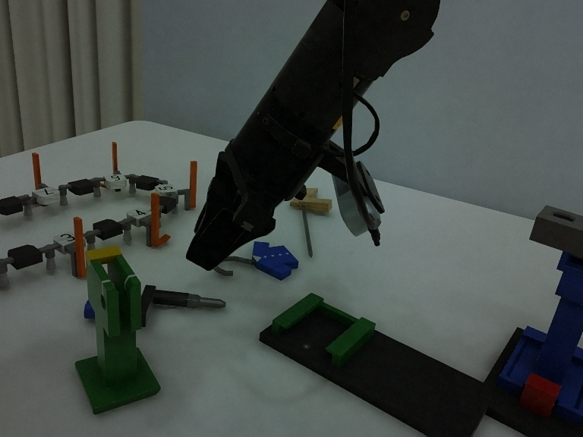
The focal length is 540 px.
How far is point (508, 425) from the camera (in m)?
0.364
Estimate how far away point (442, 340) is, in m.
0.447
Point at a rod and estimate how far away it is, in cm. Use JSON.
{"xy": [310, 205], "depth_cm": 64.3}
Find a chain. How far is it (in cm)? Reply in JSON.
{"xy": [15, 256], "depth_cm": 44.4}
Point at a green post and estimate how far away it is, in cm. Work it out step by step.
Pixel: (115, 359)
Endpoints: (93, 249), (123, 405)
Span in the image = sqrt((123 - 93)^2 + (405 - 249)^2) = 159 px
Real span: about 10.1 cm
Distance from the camera = focal length * real span / span in the image = 540 * 10.1 / 159 = 34.3 cm
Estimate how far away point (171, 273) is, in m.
0.495
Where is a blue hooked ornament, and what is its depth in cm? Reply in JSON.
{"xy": [270, 260], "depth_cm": 51.8}
